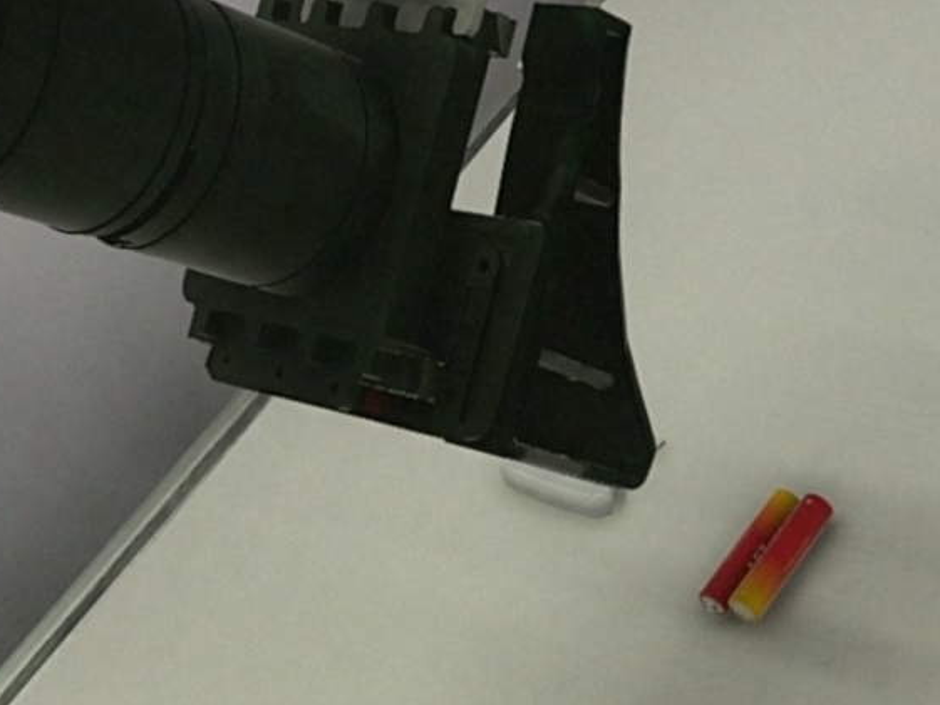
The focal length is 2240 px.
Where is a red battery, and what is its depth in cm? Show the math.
Location: (761, 595)
Endpoints: (739, 616), (824, 497)
Size in pixels = √((824 − 739)² + (616 − 497)²) = 146 px
True size ≈ 4.4 cm
Depth = focal length × true size ÷ size in pixels = 2240 × 4.4 ÷ 146 = 67.5 cm
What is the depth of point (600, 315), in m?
0.54
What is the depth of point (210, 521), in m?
0.80
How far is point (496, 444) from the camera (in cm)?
49.1
